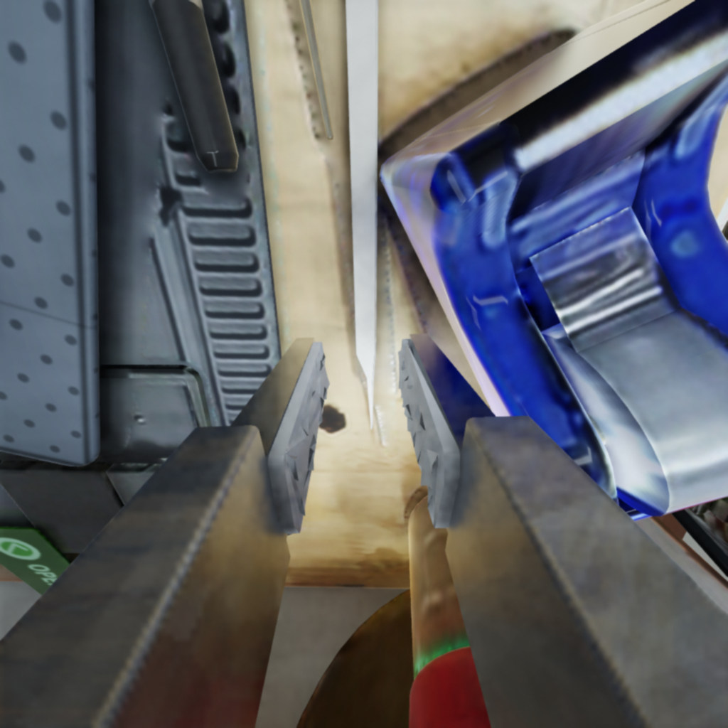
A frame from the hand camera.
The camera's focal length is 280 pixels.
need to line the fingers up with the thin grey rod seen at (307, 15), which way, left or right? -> Left
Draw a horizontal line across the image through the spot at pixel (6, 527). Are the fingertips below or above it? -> Above
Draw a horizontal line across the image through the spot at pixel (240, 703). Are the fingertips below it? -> No
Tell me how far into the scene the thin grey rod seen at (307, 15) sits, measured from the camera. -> 5 centimeters
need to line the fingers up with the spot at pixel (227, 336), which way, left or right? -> Left
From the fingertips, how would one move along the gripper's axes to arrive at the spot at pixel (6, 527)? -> 14 centimeters left, then 8 centimeters down, then 1 centimeter forward
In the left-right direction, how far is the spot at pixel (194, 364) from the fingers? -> 5 centimeters left
